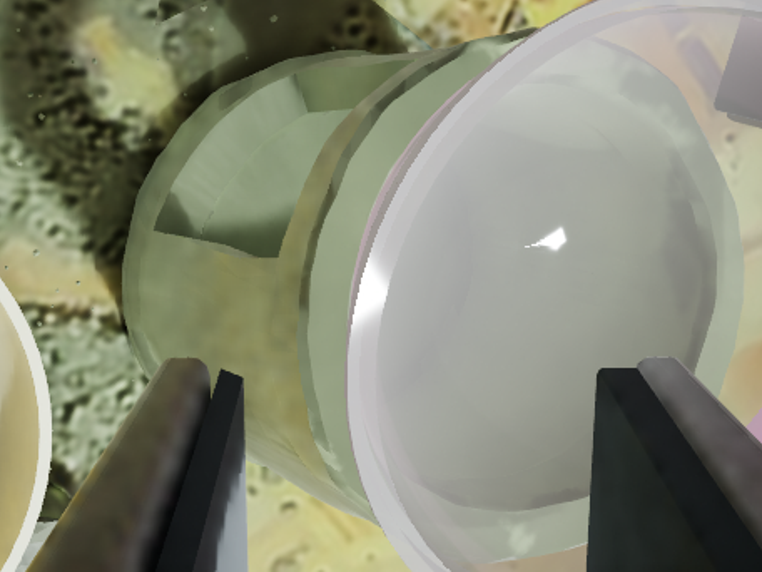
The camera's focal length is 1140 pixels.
nearest fingertip candidate the point at (2, 308) vs the point at (406, 49)	The point at (2, 308).
